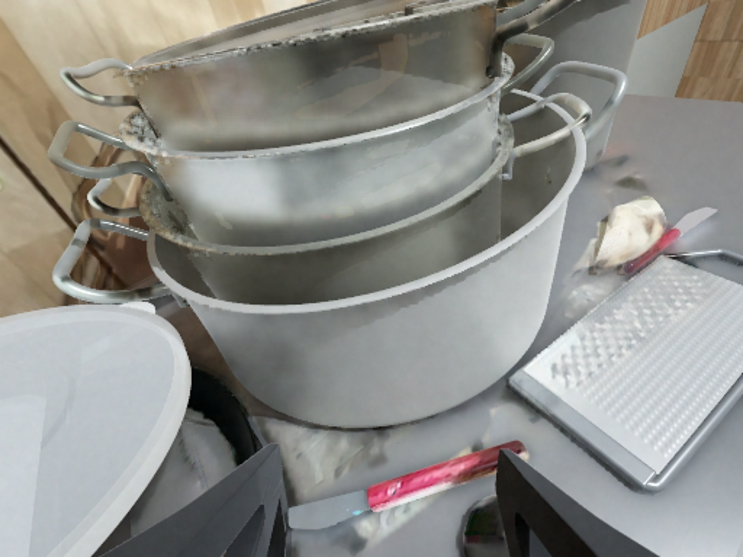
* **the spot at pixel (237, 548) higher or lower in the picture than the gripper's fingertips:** Lower
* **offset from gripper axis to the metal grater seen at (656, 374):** Right by 8 in / down by 3 in
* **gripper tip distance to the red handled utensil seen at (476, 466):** 7 in
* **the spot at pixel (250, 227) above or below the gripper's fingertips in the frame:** Above
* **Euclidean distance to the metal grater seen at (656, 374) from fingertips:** 11 in
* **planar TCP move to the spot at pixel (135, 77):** Left by 6 in / up by 5 in
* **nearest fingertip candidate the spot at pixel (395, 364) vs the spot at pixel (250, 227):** The spot at pixel (395, 364)
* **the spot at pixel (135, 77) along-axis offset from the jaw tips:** 6 in
